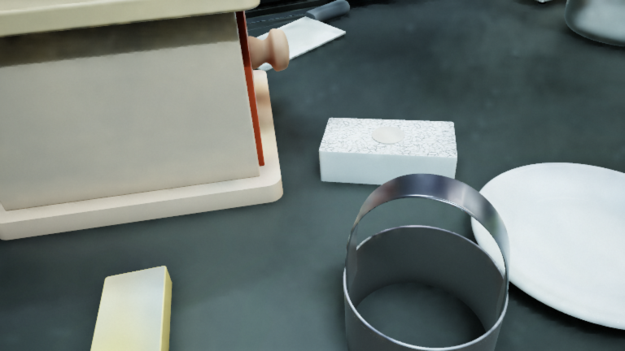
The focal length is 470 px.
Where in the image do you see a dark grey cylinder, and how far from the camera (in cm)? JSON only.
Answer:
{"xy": [456, 264], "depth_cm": 18.0}

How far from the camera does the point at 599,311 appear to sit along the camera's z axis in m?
0.166

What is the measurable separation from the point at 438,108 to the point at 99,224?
22.2 cm

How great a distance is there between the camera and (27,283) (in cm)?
21.1

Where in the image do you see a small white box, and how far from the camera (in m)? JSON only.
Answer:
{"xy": [399, 152], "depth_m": 0.240}

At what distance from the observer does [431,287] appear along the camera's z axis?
0.638ft

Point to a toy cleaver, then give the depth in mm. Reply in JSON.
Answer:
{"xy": [308, 33], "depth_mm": 435}

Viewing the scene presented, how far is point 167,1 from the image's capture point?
0.180 metres

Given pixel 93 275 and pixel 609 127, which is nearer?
pixel 93 275

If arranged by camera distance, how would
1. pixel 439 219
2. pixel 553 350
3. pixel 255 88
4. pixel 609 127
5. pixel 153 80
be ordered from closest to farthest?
pixel 553 350 → pixel 153 80 → pixel 439 219 → pixel 609 127 → pixel 255 88

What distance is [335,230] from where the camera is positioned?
22.6cm

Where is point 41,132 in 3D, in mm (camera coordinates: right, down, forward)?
(-124, -20, 214)

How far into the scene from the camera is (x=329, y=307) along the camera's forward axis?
0.189 metres

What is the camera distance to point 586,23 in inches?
15.11

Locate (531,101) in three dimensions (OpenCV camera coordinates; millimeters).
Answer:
(149, -51, 317)

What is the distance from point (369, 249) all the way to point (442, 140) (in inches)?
3.76

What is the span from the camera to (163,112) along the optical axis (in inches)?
8.52

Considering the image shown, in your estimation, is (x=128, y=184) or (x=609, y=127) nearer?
(x=128, y=184)

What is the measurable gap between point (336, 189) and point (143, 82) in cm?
11.0

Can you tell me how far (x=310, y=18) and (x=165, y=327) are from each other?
1.179 ft
